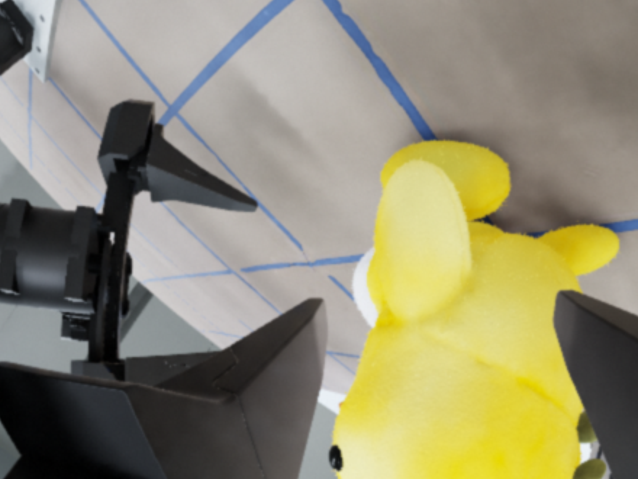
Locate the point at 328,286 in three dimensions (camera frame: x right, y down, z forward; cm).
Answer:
(1.2, 6.0, 55.6)

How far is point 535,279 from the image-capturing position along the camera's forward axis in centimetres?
17.8

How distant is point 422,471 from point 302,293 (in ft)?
1.599

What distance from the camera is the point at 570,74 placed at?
188 millimetres

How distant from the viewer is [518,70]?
205 mm

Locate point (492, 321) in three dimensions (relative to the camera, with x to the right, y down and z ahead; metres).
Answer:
(0.070, 0.034, 0.166)

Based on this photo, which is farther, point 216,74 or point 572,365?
point 216,74

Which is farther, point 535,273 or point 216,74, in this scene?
point 216,74

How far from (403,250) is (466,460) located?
0.092m

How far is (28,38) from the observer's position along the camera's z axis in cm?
42.1

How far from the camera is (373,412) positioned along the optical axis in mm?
165

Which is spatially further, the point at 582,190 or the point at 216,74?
the point at 216,74

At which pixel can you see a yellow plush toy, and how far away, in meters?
(442, 405), 0.151 meters

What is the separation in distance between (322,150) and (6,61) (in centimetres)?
42.1

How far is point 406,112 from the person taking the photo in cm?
27.3

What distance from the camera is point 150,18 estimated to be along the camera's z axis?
332mm

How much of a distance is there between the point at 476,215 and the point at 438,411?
0.130 metres

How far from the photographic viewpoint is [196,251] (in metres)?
0.736
